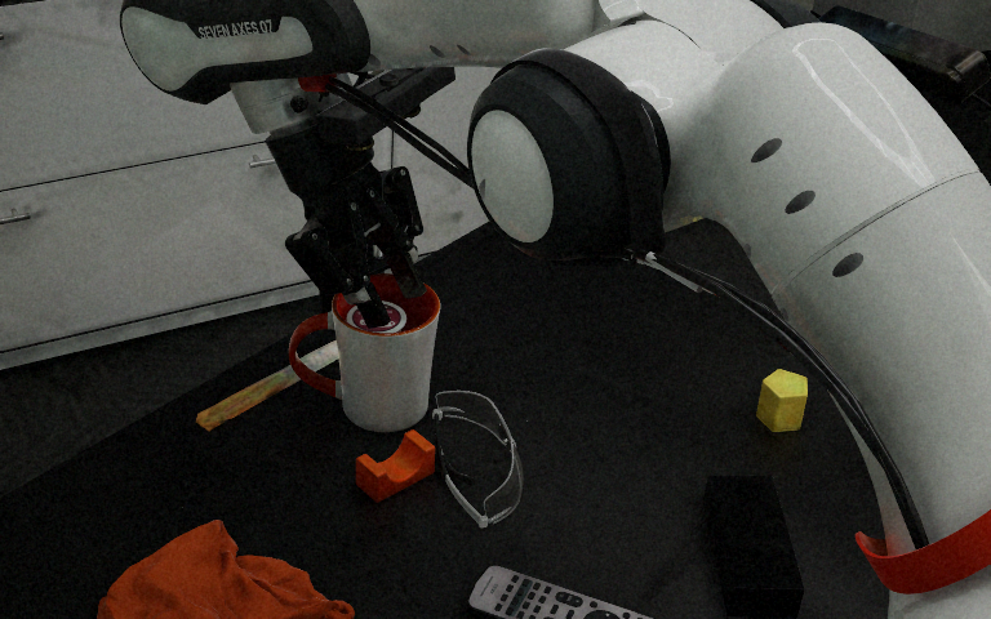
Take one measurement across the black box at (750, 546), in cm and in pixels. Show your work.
Physical size ~ 5.9 cm
Edges: (715, 554), (790, 538)
Apparent size = sqrt((790 - 715)**2 + (554 - 538)**2) = 77 px
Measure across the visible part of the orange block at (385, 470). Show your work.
Physical size ~ 7.0 cm
Edges: (357, 485), (433, 445)
Apparent size = sqrt((433 - 357)**2 + (485 - 445)**2) = 86 px
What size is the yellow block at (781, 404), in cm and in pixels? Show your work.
Physical size ~ 5.4 cm
Edges: (776, 431), (788, 371)
Apparent size = sqrt((788 - 776)**2 + (431 - 371)**2) = 61 px
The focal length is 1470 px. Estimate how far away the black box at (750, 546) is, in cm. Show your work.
Distance = focal length * physical size / apparent size = 1470 * 5.9 / 77 = 112.6 cm
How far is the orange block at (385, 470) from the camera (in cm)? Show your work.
Distance = focal length * physical size / apparent size = 1470 * 7.0 / 86 = 119.7 cm
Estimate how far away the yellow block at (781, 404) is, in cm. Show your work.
Distance = focal length * physical size / apparent size = 1470 * 5.4 / 61 = 130.1 cm
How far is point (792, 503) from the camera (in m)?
1.212
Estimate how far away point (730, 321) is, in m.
1.419
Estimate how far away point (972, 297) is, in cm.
61.5
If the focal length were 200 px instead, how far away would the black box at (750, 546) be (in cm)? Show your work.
Distance = focal length * physical size / apparent size = 200 * 5.9 / 77 = 15.3 cm
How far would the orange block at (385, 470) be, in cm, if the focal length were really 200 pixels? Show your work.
Distance = focal length * physical size / apparent size = 200 * 7.0 / 86 = 16.3 cm
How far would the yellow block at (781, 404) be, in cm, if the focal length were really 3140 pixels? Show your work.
Distance = focal length * physical size / apparent size = 3140 * 5.4 / 61 = 278.0 cm
